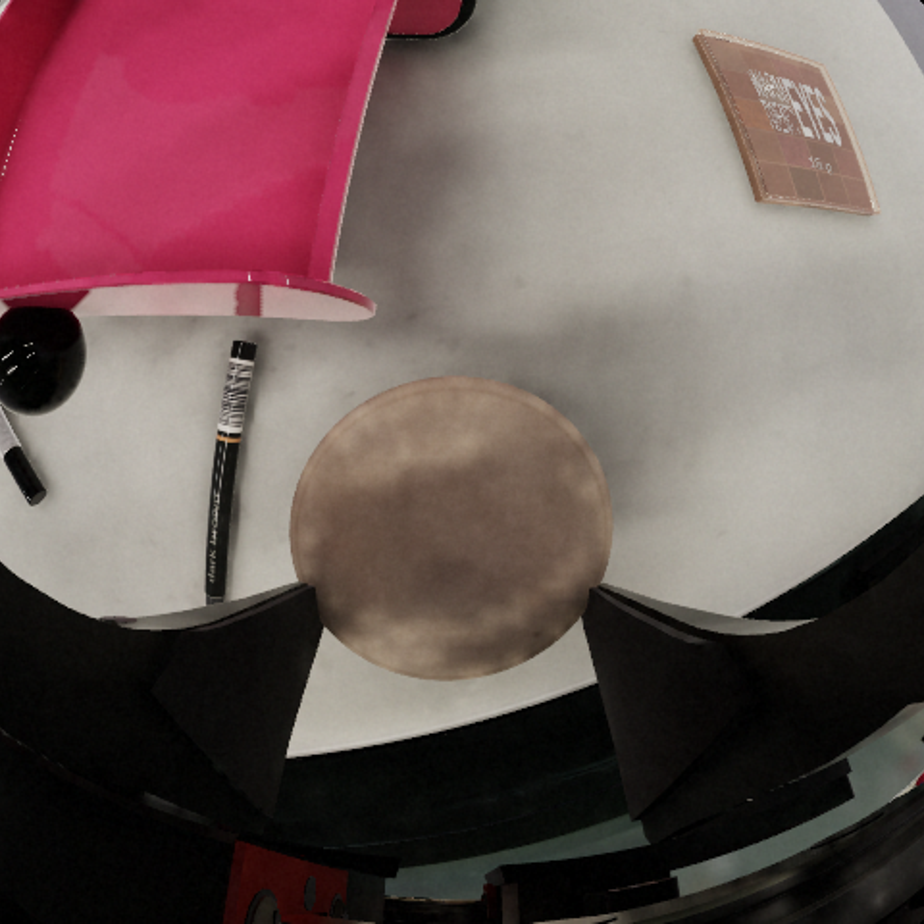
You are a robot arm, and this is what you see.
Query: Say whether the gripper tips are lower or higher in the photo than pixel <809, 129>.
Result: Lower.
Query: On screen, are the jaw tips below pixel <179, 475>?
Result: Yes.
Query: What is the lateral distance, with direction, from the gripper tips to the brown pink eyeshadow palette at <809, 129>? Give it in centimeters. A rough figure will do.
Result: Right by 19 cm.
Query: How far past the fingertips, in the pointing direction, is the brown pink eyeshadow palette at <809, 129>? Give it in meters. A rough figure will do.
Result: Around 0.14 m.
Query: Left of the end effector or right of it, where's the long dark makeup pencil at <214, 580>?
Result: Left.
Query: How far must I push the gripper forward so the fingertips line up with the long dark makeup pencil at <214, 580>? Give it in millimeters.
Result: Around 29 mm.
